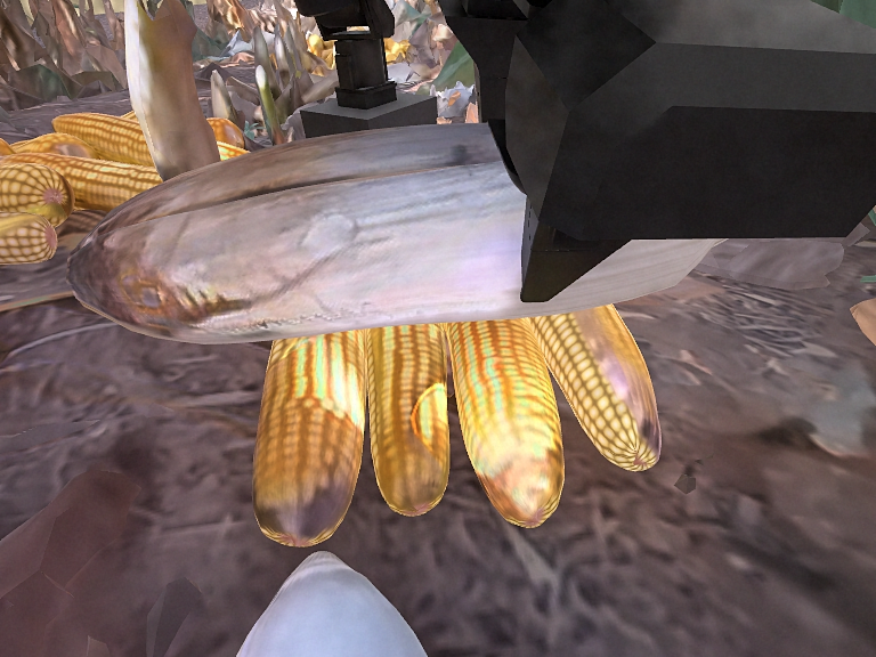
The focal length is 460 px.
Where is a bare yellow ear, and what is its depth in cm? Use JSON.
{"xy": [411, 391], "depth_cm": 22.7}
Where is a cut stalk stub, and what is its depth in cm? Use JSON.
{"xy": [156, 104], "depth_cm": 25.8}
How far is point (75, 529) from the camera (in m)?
0.18
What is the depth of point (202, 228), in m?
0.15
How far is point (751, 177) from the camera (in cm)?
7.0
